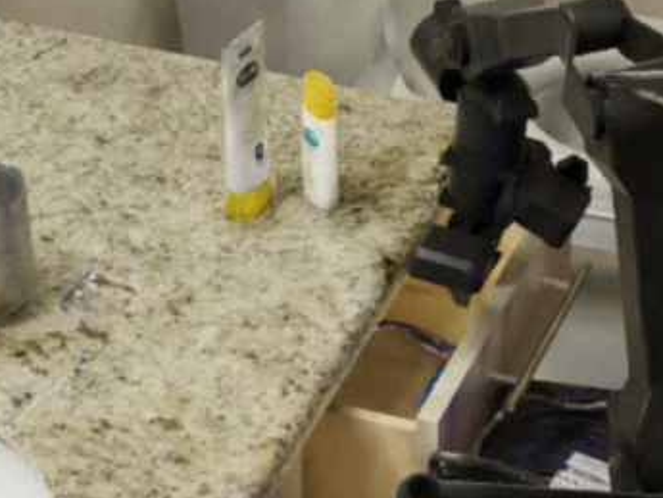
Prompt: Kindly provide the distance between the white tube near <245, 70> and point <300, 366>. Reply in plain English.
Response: About 26 cm apart.

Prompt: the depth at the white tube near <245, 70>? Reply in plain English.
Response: Close to 270 cm.

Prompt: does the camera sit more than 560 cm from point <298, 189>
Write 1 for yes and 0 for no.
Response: 0

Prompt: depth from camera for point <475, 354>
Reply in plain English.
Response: Looks like 268 cm.

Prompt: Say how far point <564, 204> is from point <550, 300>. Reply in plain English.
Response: roughly 25 cm

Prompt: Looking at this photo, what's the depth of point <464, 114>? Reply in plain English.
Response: 260 cm, roughly.

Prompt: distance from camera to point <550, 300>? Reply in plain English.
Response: Maybe 288 cm.

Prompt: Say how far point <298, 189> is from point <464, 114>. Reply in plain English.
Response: My estimate is 24 cm.

